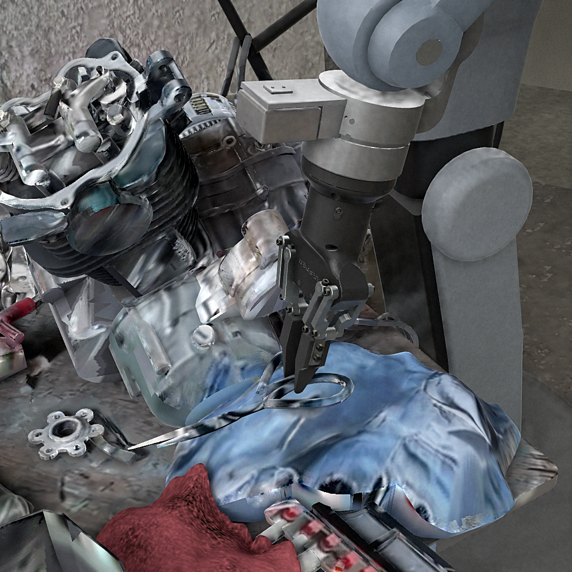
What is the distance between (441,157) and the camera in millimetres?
1102

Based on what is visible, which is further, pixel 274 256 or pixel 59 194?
pixel 274 256

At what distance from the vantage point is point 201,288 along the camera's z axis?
32.70 inches

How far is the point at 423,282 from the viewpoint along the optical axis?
1193 millimetres

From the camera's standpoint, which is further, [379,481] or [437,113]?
[379,481]

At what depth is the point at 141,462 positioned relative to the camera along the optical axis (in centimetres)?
86.3

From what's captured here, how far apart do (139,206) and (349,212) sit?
7.03 inches

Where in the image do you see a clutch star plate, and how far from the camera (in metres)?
(63, 422), 0.899 metres

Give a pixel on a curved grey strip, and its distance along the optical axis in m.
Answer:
(94, 435), 0.886 m

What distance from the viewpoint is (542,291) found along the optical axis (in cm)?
238.5

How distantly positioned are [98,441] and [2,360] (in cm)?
15.9

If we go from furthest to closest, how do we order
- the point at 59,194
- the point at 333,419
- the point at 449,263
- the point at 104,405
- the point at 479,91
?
the point at 449,263 > the point at 479,91 > the point at 104,405 > the point at 333,419 > the point at 59,194

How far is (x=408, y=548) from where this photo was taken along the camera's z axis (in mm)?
722

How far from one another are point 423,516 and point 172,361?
0.26 metres

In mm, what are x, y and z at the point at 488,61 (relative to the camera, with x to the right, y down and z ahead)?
(229, -254, 1017)

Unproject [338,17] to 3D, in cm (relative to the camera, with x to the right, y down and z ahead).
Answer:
(3.3, -16.9, 56.7)

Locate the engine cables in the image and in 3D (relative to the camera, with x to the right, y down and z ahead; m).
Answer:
(384, 323), at (0.108, 0.041, 0.994)

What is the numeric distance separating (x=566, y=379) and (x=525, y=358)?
11.0cm

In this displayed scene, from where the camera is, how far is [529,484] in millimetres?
819

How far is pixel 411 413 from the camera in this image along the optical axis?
30.98 inches

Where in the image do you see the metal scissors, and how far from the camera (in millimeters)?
[267,391], 729 millimeters
